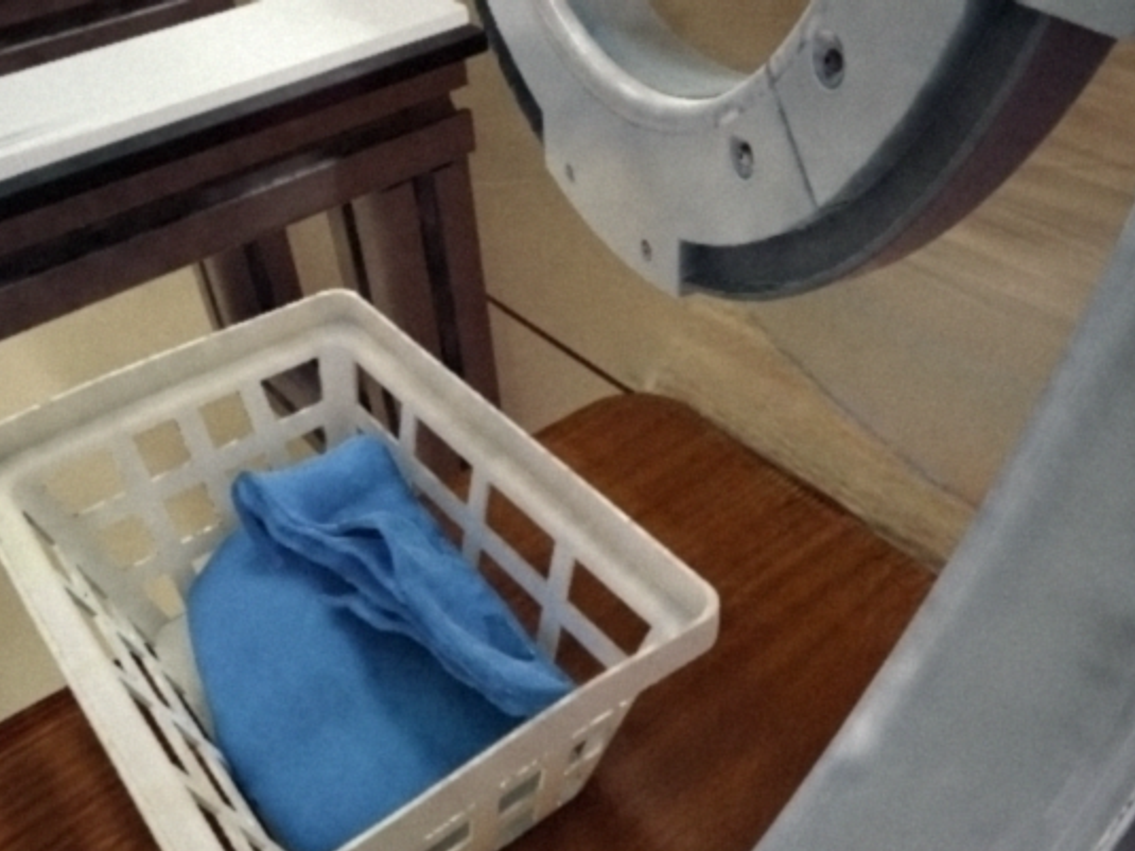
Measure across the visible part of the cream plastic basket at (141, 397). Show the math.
Actual span ~ 10.4 cm
Edge pixels: (93, 729), (565, 464)
Apparent span = sqrt((565 - 93)**2 + (729 - 464)**2) = 541 px
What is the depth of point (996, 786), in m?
0.12
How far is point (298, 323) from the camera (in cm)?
29.4
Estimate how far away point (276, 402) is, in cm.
55.7
